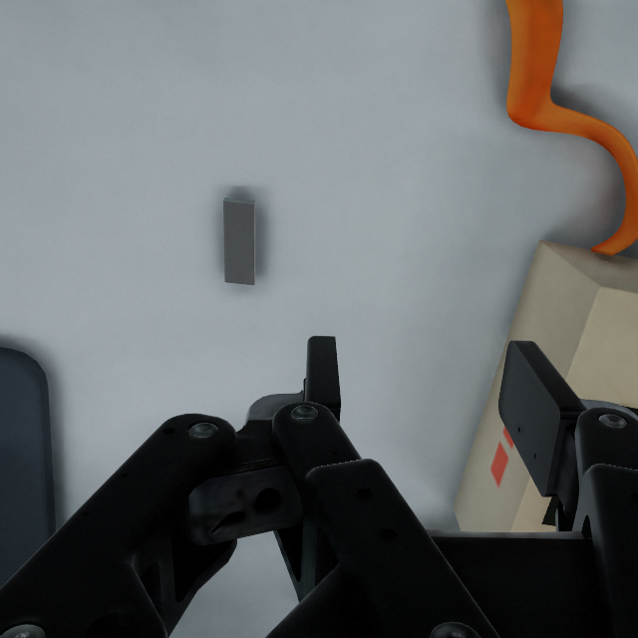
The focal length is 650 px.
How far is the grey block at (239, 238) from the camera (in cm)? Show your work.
Physical span ≈ 3.4 cm
Opposite edges: (239, 199), (239, 284)
Span in pixels = 284 − 199 = 85 px
Depth = focal length × physical span / span in pixels = 650 × 3.4 / 85 = 26.0 cm
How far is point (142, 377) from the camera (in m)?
0.282
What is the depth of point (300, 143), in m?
0.249
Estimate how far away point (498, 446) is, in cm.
27.0
